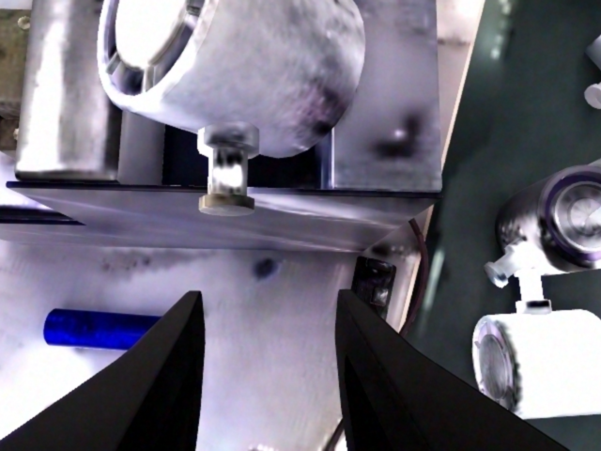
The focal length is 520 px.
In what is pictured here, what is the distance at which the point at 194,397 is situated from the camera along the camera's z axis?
103 millimetres

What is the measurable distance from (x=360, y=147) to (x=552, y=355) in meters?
0.166

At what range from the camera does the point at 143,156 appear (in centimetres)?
17.1

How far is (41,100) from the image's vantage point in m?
0.148

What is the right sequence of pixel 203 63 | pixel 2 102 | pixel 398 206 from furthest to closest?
pixel 2 102, pixel 398 206, pixel 203 63

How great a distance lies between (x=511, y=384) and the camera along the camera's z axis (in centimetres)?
25.5

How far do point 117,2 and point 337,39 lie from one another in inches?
2.44

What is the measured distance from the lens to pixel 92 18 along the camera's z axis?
0.153 metres

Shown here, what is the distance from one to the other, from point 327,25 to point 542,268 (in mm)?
210

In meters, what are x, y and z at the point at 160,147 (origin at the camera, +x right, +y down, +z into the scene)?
(-0.053, -0.029, 0.196)

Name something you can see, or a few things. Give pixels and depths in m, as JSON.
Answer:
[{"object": "black cord", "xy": [414, 307], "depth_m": 0.278}]

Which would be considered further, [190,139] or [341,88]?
[190,139]

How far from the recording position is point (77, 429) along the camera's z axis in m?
0.060

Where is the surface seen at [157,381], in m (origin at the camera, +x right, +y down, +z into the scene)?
(-0.020, 0.022, 0.074)

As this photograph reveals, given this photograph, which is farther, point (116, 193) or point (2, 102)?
point (2, 102)

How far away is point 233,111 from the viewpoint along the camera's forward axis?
131mm

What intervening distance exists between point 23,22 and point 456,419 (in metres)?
0.196

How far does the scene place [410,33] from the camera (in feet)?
0.519
